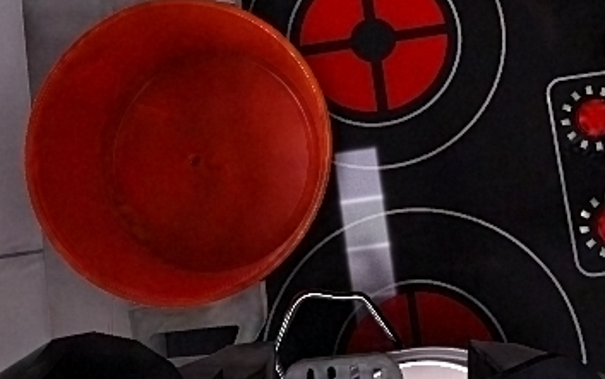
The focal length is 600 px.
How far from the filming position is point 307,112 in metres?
0.199

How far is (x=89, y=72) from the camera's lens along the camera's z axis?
7.16 inches

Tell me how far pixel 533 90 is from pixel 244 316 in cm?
12.0

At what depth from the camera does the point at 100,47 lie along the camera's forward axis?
17.6cm

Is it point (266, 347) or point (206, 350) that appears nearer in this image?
point (266, 347)

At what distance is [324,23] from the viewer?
204 mm

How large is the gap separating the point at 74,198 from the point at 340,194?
83 mm

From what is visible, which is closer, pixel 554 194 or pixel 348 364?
pixel 348 364

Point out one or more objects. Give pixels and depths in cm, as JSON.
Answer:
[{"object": "red pot", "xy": [155, 102], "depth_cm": 20.7}]

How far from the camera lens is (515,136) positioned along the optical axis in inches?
7.69

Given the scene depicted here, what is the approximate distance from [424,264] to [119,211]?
104mm

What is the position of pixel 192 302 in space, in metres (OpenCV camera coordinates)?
(-0.029, 0.030, 0.163)

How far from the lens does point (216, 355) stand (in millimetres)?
126

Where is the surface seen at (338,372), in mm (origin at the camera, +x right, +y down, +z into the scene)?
(10, 50, 167)

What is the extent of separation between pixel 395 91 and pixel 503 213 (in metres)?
0.055

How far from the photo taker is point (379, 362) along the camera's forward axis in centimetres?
16.6

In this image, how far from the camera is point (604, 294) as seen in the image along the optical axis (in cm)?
19.1
